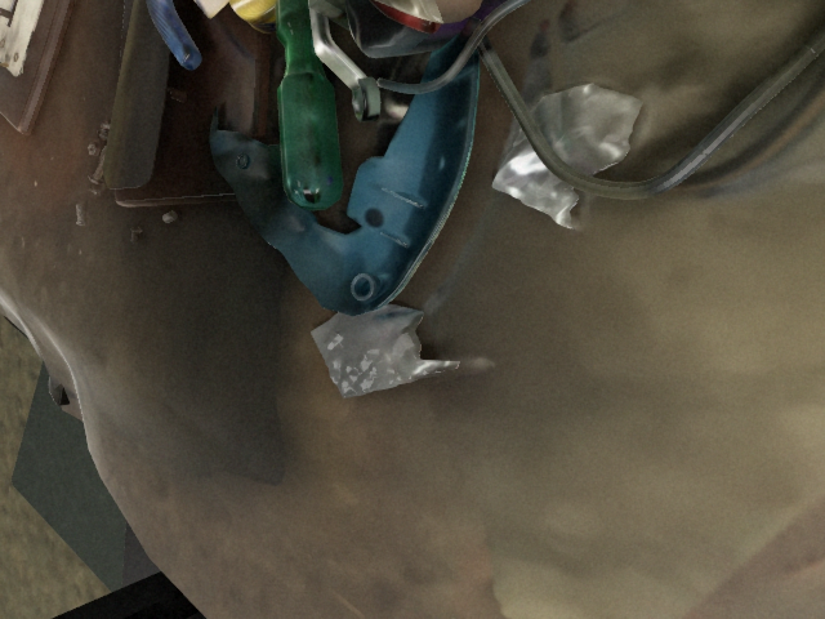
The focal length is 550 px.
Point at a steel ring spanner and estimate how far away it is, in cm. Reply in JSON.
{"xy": [333, 56], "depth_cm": 24.4}
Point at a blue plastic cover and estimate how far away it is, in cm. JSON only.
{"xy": [428, 161], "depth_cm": 24.1}
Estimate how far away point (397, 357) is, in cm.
24.4
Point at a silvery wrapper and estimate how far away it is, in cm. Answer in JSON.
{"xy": [395, 360], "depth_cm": 24.5}
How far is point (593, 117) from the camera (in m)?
0.21
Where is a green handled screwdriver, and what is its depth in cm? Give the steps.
Pixel: (306, 181)
Endpoints: (278, 106), (334, 102)
Apparent size = √((334 − 278)² + (106 − 102)²) = 56 px
Actual size ≈ 2.6 cm
Distance from the camera = focal length × actual size / apparent size = 550 × 2.6 / 56 = 25.5 cm
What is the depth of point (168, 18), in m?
0.28
